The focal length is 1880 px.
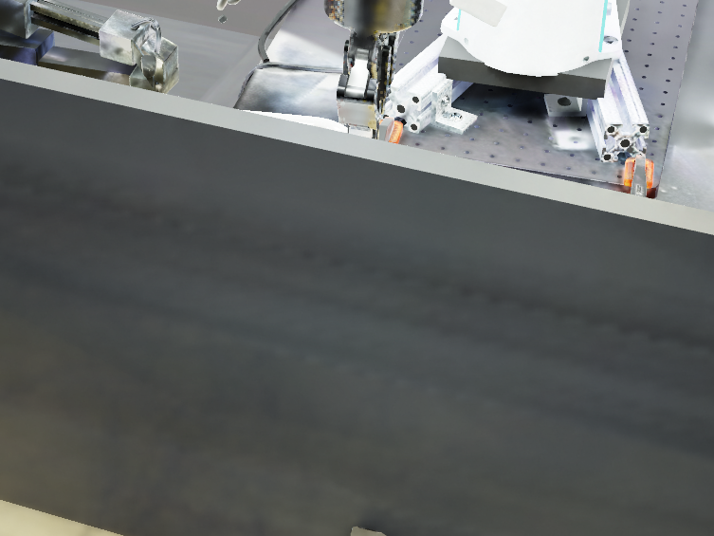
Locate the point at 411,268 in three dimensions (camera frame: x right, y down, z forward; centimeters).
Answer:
(2.5, 0.0, 86.9)

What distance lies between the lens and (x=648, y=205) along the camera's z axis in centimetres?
81.9

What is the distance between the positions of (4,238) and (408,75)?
996 mm

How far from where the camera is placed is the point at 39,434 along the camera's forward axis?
1053 millimetres

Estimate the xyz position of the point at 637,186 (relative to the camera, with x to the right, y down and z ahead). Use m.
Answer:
(0.264, -0.077, 1.768)

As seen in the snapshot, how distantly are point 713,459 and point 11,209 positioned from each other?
0.36 metres

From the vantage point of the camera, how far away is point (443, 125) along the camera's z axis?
1.90 m

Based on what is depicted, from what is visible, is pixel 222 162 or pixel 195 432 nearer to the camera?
pixel 222 162

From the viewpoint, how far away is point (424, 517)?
0.97 m

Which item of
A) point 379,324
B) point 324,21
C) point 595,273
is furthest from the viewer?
point 324,21

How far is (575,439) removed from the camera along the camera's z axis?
0.88m

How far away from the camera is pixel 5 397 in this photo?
1.04 meters

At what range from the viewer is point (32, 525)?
3.796 feet

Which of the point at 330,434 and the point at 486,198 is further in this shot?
the point at 330,434

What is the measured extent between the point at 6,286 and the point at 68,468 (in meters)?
0.15

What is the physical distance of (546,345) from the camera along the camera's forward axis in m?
0.86

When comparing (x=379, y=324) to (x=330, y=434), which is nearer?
(x=379, y=324)

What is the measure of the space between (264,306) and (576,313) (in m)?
0.16

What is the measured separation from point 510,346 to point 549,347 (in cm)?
1.9

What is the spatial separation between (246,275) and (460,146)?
0.99m

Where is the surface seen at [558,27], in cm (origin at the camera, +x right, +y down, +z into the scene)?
(19.9, -23.7, 185.3)

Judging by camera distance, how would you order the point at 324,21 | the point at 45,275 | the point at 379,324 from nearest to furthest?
the point at 379,324 < the point at 45,275 < the point at 324,21

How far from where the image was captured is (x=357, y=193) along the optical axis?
0.86 metres
